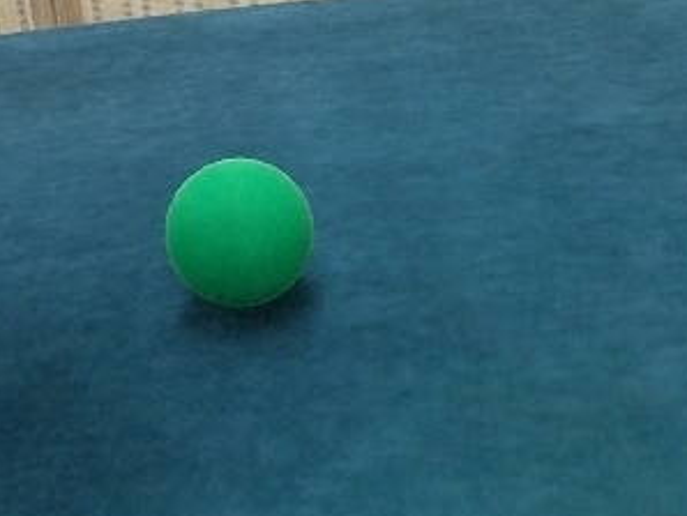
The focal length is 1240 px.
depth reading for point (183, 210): 51 cm.
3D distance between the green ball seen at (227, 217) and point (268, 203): 2 cm.
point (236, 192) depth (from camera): 50 cm.
